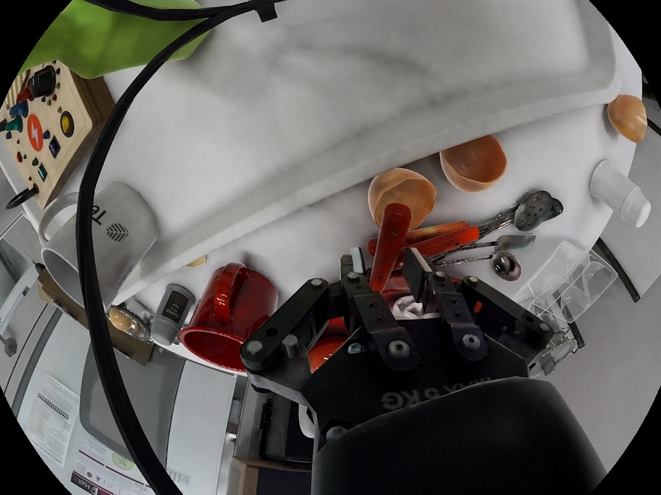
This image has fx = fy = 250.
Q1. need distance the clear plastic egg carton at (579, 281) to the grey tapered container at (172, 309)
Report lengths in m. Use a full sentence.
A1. The straight-line distance between the clear plastic egg carton at (579, 281) and the grey tapered container at (172, 309) is 0.51 m.

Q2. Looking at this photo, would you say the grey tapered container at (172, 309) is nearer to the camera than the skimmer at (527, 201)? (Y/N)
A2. N.

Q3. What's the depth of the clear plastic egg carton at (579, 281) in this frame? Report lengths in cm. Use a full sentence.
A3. Seen from the camera, the clear plastic egg carton at (579, 281) lies at a depth of 20 cm.

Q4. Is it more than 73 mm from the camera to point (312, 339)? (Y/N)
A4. Y.

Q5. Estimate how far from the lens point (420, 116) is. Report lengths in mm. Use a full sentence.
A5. Point (420, 116) is at a depth of 129 mm.

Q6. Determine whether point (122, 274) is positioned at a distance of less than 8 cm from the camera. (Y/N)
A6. N.

